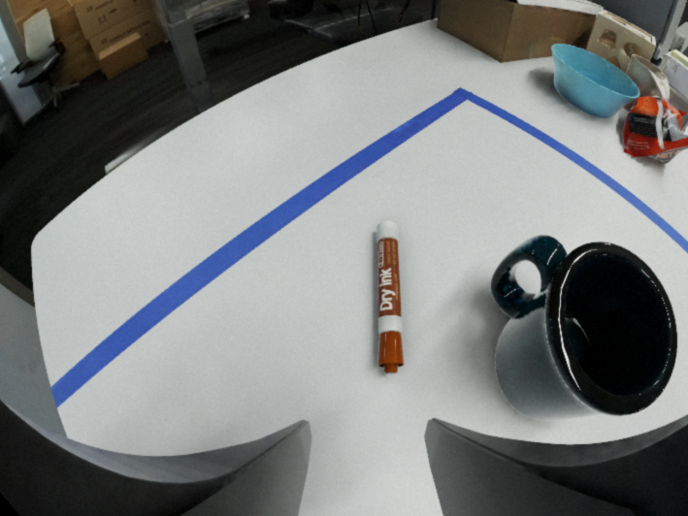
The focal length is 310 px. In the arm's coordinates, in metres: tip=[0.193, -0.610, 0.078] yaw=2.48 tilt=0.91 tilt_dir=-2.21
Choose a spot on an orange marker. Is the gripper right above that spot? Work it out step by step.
Orange marker: pixel (392, 290)
Spot straight below the gripper: (366, 425)
Error right in the picture ≈ 0.019 m
Error up in the picture ≈ 0.095 m
Picture right, in the arm's axes = (cos(yaw), sin(yaw)) = (cos(2.48), sin(2.48)) = (-0.789, 0.614)
Picture up, in the arm's axes = (-sin(yaw), cos(yaw)) = (-0.614, -0.789)
Move = error right · picture right + error up · picture up = 0.019 · (-0.789, 0.614) + 0.095 · (-0.614, -0.789) = (-0.073, -0.063) m
New position = tip + move = (0.193, -0.610) + (-0.073, -0.063) = (0.120, -0.673) m
Length of the move = √((-0.073)² + (-0.063)²) = 0.096 m
Lined up (within 0.02 m)? 0.096 ≥ 0.02, so no
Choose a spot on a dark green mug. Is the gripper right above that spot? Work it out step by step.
Dark green mug: pixel (592, 316)
Spot straight below the gripper: (366, 425)
Error right in the picture ≈ 0.174 m
Error up in the picture ≈ 0.055 m
Picture right, in the arm's axes = (cos(yaw), sin(yaw)) = (cos(2.48), sin(2.48)) = (-0.789, 0.614)
Picture up, in the arm's axes = (-sin(yaw), cos(yaw)) = (-0.614, -0.789)
Move = error right · picture right + error up · picture up = 0.174 · (-0.789, 0.614) + 0.055 · (-0.614, -0.789) = (-0.171, 0.063) m
New position = tip + move = (0.193, -0.610) + (-0.171, 0.063) = (0.022, -0.547) m
Length of the move = √((-0.171)² + 0.063²) = 0.182 m
Lined up (within 0.02 m)? 0.182 ≥ 0.02, so no
